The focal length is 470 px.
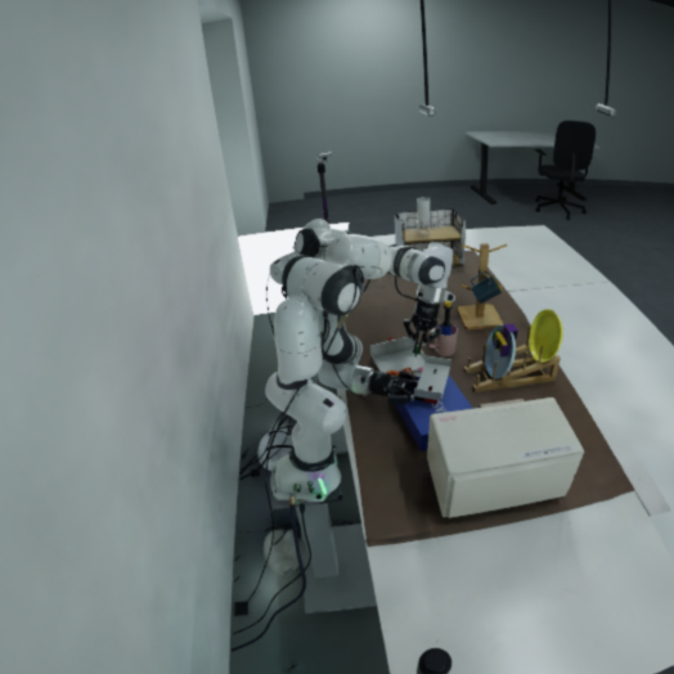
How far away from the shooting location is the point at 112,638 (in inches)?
30.18

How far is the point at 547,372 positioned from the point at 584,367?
16.4 cm

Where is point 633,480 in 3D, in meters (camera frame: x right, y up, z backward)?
(0.881, -0.414, -1.159)

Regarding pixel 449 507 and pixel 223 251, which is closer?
pixel 449 507

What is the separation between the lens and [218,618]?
1.481 meters

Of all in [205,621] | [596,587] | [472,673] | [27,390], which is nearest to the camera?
[27,390]

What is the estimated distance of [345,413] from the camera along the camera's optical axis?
1.187 m

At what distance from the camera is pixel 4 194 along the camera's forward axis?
2.144 feet

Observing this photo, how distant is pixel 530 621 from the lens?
2.896ft

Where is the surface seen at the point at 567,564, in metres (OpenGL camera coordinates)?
(0.583, -0.563, -0.988)

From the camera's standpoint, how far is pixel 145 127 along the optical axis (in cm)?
140.8

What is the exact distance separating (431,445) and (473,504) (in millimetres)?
198

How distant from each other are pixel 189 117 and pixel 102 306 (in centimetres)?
138.5

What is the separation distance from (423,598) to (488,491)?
0.988 feet

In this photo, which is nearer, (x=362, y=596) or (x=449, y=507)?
(x=449, y=507)

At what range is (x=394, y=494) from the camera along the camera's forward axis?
1235mm

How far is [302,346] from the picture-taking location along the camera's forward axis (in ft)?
3.581
